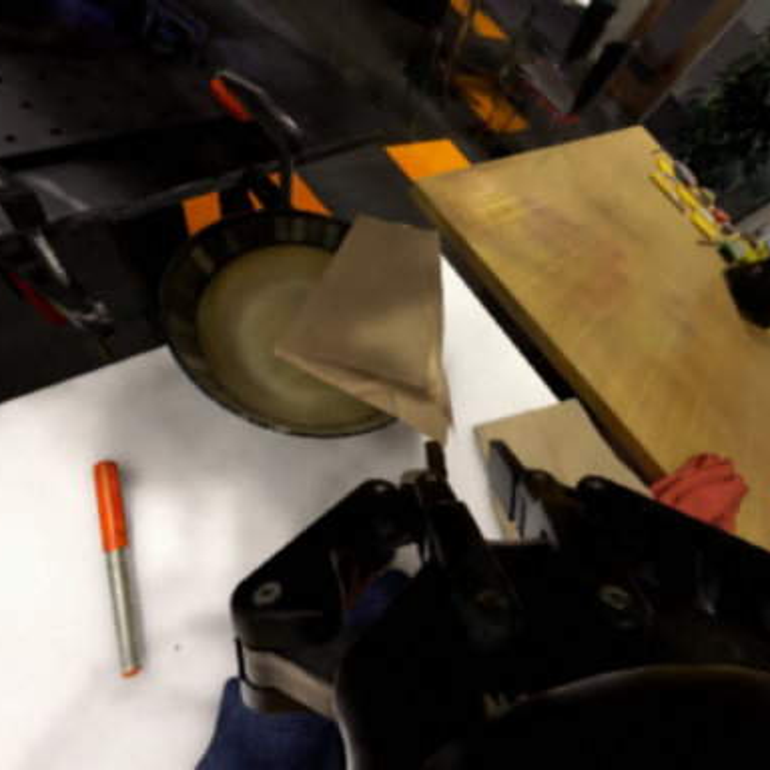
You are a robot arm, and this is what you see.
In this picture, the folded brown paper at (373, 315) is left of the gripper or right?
left

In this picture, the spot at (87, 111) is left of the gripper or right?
left

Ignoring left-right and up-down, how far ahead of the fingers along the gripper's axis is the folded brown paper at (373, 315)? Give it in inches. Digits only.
3.6

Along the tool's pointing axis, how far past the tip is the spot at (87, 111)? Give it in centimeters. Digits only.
14.3

